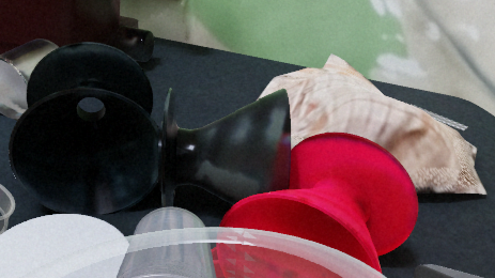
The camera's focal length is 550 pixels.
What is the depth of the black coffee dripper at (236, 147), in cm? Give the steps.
Real size ≈ 7.3 cm
Opposite edges: (158, 147), (290, 147)
Size in the image = 290 - 158 = 132 px
Distance = focal length * real size / size in the image = 550 * 7.3 / 132 = 30.4 cm
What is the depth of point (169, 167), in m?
0.321
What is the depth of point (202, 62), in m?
0.552
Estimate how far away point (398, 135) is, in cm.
36.2
